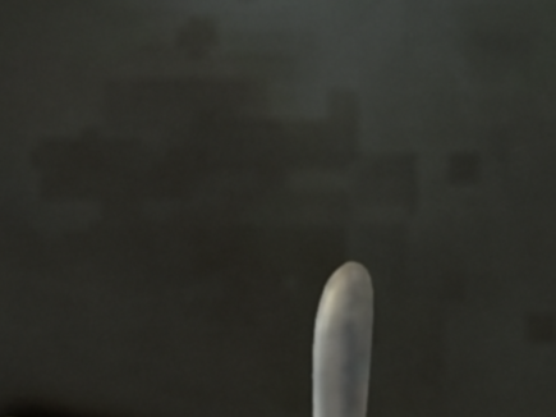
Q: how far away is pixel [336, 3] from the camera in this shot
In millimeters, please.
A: approximately 184 mm
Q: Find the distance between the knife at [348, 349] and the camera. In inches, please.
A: approximately 4.6 in
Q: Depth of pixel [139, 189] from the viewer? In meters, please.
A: approximately 0.200 m
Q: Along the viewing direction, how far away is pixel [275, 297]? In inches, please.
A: approximately 8.0 in
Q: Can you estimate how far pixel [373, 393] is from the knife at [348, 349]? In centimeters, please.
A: approximately 9.7 cm
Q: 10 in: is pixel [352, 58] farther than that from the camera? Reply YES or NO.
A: NO
